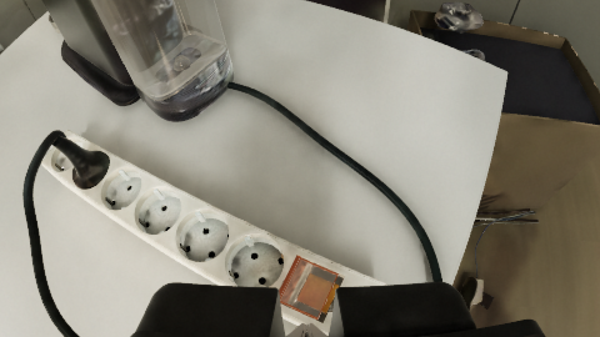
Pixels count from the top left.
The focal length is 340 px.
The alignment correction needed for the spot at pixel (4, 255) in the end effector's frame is 32 cm to the left and 6 cm down.
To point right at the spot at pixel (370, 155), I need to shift 6 cm to the right and 2 cm up.
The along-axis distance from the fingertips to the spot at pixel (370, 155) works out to 17 cm.
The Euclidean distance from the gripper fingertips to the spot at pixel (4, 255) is 33 cm.
